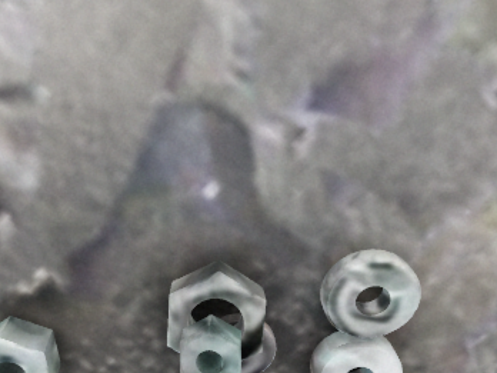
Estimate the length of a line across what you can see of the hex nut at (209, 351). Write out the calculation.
Real size ≈ 1.3 cm
Edges: (179, 351), (241, 351)
Size in the image = 241 - 179 = 62 px
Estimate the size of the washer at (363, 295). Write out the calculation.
Real size ≈ 2.3 cm
Edges: (325, 315), (413, 271)
Size in the image = sqrt((413 - 325)^2 + (315 - 271)^2) = 98 px
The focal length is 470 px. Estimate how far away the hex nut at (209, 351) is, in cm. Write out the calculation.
Depth = focal length * real size / size in the image = 470 * 1.3 / 62 = 9.9 cm
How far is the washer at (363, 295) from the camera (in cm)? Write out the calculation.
Depth = focal length * real size / size in the image = 470 * 2.3 / 98 = 11.0 cm
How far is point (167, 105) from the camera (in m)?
0.10
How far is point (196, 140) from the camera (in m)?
0.10
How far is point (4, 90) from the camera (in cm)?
9.8
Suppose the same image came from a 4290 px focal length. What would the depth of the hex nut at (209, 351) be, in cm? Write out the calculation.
Depth = focal length * real size / size in the image = 4290 * 1.3 / 62 = 90.0 cm
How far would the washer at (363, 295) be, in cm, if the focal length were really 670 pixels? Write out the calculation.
Depth = focal length * real size / size in the image = 670 * 2.3 / 98 = 15.7 cm
